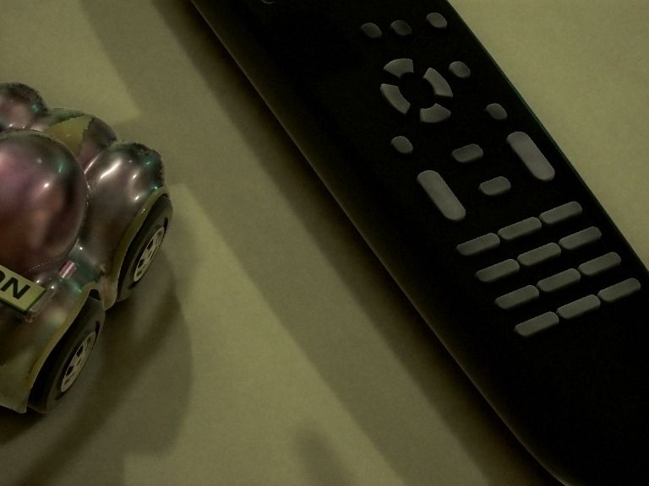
Let me know the depth of the spot at (x=647, y=321). Tell me briefly.
Close to 543 mm.
How far does the camera sit from the spot at (x=400, y=99)? Tell me briefly.
Roughly 566 mm from the viewpoint.
Work out how far the spot at (x=116, y=265) is from the spot at (x=388, y=363). Tell me briefly.
Approximately 75 mm.
Checking: how far is the spot at (x=220, y=26) from my camera right now? Tell me briefly.
Close to 589 mm.
What is the distance between the camera and the spot at (x=116, y=265)? Tell me briefly.
520 mm from the camera.
How long would a straight line from the spot at (x=281, y=229) to the spot at (x=220, y=26) be? Tell me briefly.
About 60 mm apart.
Distance of the spot at (x=604, y=139) from the lens? Tell me briefly.
609 mm.
Find the distance between the spot at (x=400, y=99) and the spot at (x=604, y=139). Tell me briefly.
My estimate is 72 mm.
